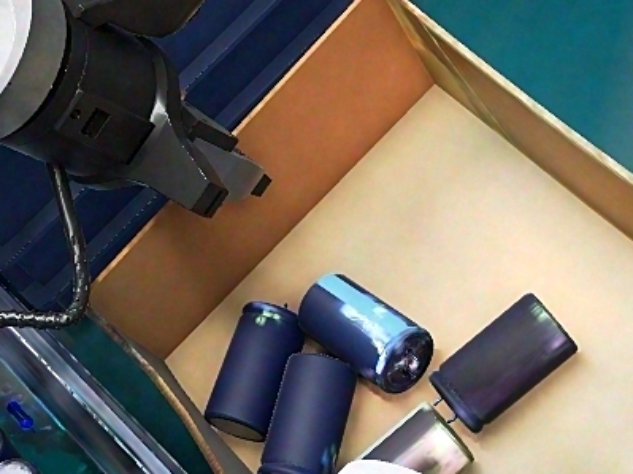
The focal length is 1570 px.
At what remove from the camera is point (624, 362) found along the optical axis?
0.713m

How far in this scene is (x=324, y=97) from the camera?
2.612ft

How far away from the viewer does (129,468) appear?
2.994 ft

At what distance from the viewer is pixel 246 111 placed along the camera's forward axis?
961 millimetres

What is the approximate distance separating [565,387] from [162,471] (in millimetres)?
282

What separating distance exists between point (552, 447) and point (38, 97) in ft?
0.904

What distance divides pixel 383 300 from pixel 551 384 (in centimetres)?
10.5

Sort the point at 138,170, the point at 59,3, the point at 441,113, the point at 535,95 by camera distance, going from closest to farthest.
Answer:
the point at 59,3, the point at 138,170, the point at 441,113, the point at 535,95

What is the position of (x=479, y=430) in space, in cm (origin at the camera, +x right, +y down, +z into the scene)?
(7.4, 8.8, 71.5)

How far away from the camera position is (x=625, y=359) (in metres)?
0.714

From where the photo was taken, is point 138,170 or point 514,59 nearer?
point 138,170

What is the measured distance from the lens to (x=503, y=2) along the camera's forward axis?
0.979 m

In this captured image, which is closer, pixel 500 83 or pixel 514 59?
pixel 500 83

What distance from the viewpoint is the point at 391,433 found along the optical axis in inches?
28.06

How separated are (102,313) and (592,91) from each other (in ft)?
1.057

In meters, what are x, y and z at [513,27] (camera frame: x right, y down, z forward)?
(0.121, -0.129, 0.965)

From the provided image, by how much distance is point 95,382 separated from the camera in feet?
3.048
